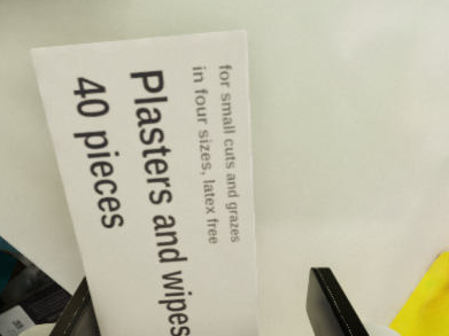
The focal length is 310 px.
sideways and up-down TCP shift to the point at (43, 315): left: 19 cm; down: 19 cm
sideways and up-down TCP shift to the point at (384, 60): right: 7 cm; up: 9 cm
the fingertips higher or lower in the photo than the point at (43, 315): higher
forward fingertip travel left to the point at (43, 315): 17 cm
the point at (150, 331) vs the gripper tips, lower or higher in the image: lower
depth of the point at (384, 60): 13 cm
